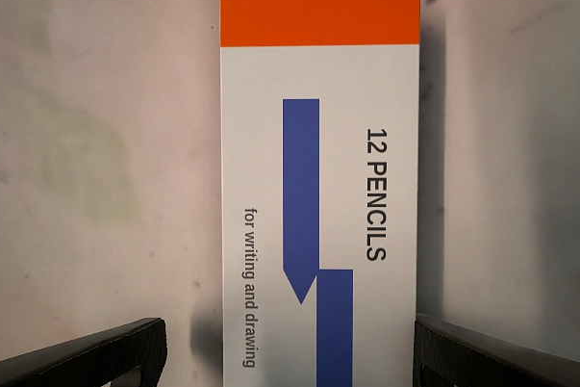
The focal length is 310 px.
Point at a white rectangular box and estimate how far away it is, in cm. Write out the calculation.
Position in the image: (312, 374)
Edges: (221, 213), (417, 213)
Size in pixels = 417 - 221 = 196 px
Real size ≈ 4.8 cm
Distance from the camera = focal length * real size / size in pixels = 310 * 4.8 / 196 = 7.6 cm
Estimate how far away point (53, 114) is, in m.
0.09
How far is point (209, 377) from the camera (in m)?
0.10
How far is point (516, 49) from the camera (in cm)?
8.8
